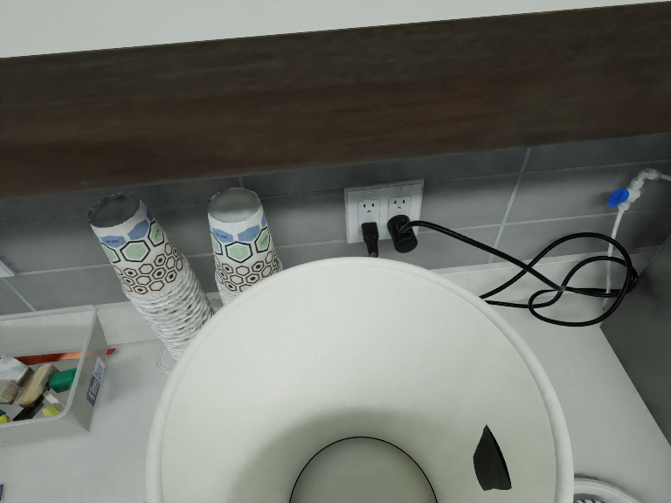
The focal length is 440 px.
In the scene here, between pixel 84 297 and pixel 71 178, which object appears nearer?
pixel 71 178

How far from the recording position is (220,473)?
0.120 metres

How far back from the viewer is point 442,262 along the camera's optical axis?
77.5 cm

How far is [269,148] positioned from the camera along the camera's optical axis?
0.180 m

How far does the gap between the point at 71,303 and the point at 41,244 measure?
5.78 inches

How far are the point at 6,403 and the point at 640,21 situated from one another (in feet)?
3.167

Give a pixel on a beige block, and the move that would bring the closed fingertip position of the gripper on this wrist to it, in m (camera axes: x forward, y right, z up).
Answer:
(42, 378), offset (0.613, -0.513, -0.169)

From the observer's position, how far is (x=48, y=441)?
71.5 centimetres

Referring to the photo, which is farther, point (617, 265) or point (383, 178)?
point (617, 265)

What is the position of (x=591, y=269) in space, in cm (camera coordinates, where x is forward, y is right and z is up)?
(81.5, 48.0, -3.4)

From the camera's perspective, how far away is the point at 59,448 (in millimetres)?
707

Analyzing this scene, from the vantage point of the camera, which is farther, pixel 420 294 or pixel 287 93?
pixel 287 93

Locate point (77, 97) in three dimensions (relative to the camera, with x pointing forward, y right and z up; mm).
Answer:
(155, -92, 55)

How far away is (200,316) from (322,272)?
0.544 m

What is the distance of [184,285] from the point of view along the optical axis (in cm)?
58.0

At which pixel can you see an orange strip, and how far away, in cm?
[65, 355], 80.5 cm

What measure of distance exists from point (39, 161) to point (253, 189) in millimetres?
442

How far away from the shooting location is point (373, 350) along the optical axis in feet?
0.488

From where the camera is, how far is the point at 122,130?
166 millimetres
